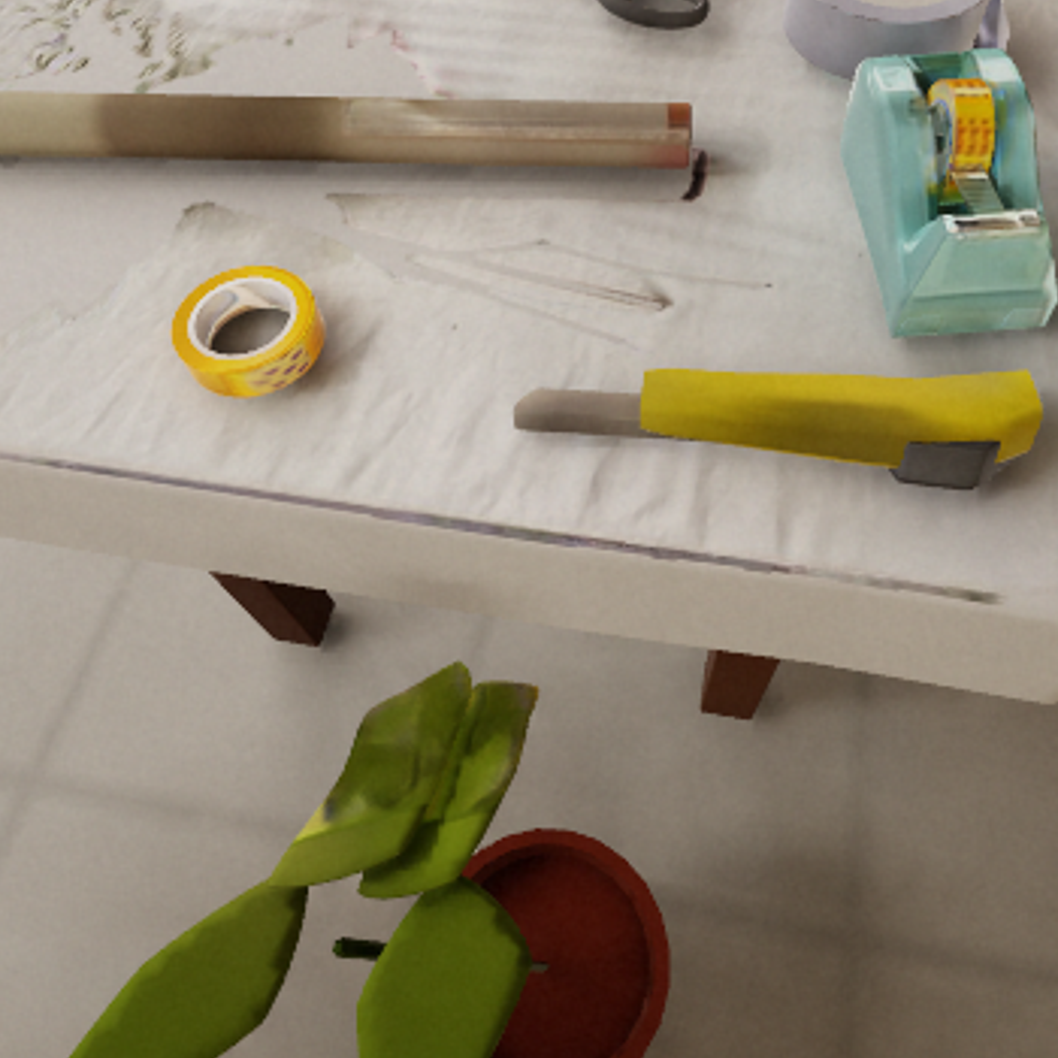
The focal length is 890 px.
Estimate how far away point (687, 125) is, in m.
0.330
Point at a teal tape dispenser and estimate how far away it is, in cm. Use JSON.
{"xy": [914, 185], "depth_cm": 29.8}
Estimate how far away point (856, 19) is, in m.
0.351
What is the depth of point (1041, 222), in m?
0.277
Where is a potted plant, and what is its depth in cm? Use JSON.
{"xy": [536, 1023], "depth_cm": 46.9}
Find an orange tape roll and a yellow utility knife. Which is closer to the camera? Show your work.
Orange tape roll: at (279, 370), depth ≈ 29.4 cm
Yellow utility knife: at (965, 430), depth ≈ 26.0 cm
Depths: 26.0 < 29.4
Closer to the camera: yellow utility knife
